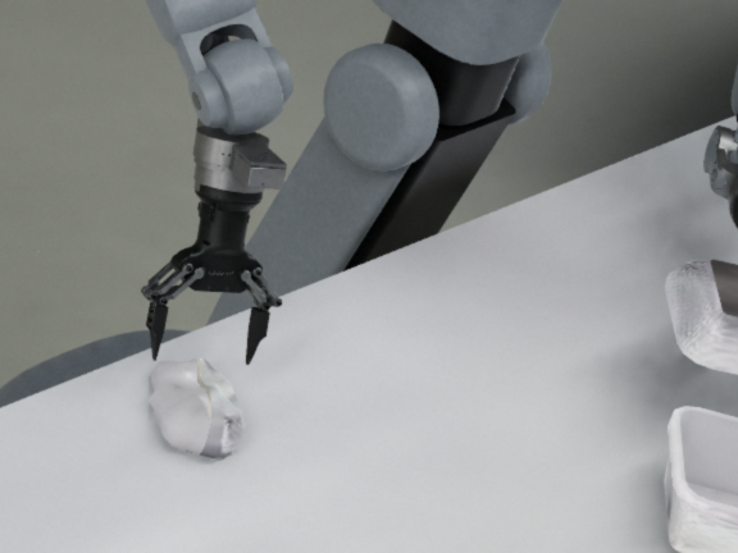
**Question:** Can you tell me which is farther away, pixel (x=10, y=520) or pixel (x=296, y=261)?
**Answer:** pixel (x=296, y=261)

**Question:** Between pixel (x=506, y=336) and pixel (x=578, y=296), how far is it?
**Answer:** 0.5 ft

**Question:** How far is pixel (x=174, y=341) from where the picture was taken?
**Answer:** 12.7 ft

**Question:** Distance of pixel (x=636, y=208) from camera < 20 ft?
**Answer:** yep

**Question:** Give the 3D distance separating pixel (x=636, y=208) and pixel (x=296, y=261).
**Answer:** 1.4 ft

